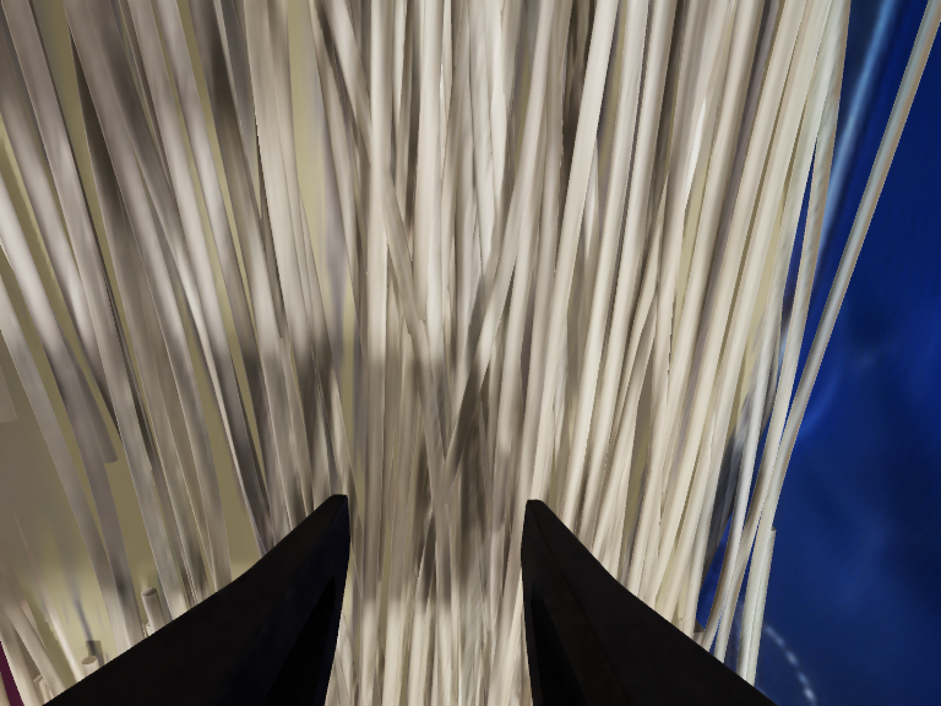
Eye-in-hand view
[request] How far is the thin stick at (592,99) displaced vertically from the end effector's aim, in the end effector frame, in millimetres?
[reply] up by 76
[request] wrist cam: point (414,302) above or below the jaws' center line, how far
I need it in millimetres.
[reply] up by 43
[request] How far ahead of your fingertips is point (723,47), counting only the way the gripper faces, in millimetres? Digits only.
[reply] 18
[request] How much farther forward along the gripper's pointing direction is the thin stick at (592,99) than the fingertips, in millimetres? Digits only.
[reply] 12
